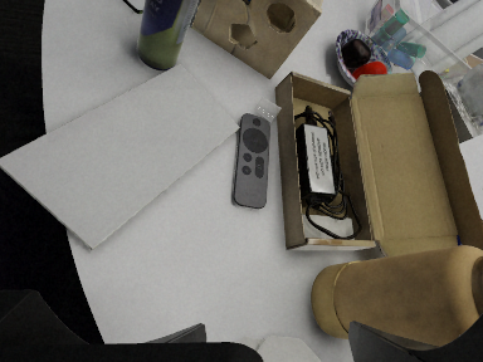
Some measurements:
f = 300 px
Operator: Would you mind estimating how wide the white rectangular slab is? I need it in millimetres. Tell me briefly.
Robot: Roughly 118 mm.
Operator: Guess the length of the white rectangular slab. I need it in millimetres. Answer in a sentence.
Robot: It's 226 mm long.
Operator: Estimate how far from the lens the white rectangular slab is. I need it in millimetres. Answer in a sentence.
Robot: The white rectangular slab sits about 302 mm away.
